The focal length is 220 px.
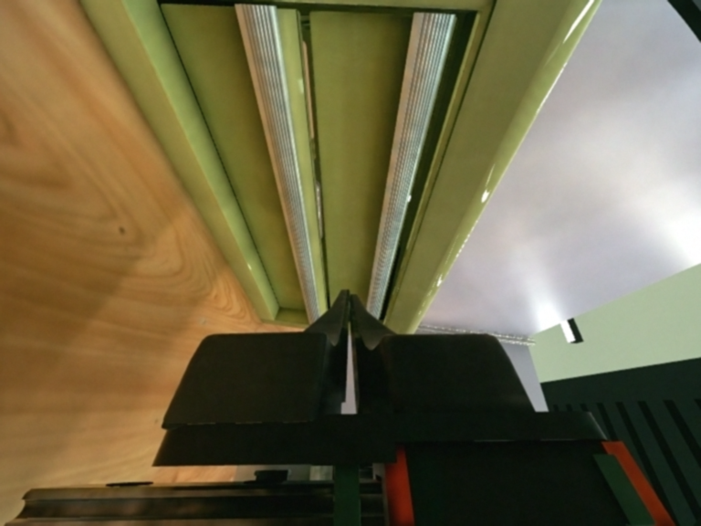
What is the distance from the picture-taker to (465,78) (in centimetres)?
8.5

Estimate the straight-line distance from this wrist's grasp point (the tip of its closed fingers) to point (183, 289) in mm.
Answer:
110

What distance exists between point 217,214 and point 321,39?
0.375 feet

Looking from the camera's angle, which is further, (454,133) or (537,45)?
(454,133)

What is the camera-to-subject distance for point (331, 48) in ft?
0.317

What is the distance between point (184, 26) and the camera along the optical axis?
3.78 inches

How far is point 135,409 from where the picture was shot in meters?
0.124

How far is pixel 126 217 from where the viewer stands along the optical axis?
0.355 feet

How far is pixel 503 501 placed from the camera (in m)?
0.026

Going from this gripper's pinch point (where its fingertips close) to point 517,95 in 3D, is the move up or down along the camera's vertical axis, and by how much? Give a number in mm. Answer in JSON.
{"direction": "up", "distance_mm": 80}

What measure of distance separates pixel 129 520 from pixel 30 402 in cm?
10.7

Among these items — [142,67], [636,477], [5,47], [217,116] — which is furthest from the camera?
[217,116]

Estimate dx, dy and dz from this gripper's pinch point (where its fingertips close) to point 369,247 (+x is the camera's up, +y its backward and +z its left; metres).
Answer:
(0.031, -0.035, -0.016)

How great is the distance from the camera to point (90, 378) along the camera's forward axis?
101mm

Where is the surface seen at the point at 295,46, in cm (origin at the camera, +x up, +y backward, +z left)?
(9.2, -9.5, 2.3)

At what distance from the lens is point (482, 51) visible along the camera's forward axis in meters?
0.078

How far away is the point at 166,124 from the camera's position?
4.40 inches

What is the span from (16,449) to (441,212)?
201 millimetres

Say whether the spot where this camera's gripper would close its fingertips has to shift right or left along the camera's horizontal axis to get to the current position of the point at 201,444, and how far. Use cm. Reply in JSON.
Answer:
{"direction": "left", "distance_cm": 1.8}

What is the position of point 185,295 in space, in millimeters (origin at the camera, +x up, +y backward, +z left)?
(-22, -151, 111)

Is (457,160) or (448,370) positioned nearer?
(448,370)

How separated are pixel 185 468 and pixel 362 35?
29.2 cm

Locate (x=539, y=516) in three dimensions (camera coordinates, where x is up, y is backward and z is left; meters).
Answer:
(-0.028, -0.025, -0.021)

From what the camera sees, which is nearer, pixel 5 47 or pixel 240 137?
pixel 5 47

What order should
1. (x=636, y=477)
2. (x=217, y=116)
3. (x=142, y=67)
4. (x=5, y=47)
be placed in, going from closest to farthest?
(x=636, y=477)
(x=5, y=47)
(x=142, y=67)
(x=217, y=116)

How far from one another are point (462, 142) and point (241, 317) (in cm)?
23.1

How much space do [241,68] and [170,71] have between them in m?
0.031
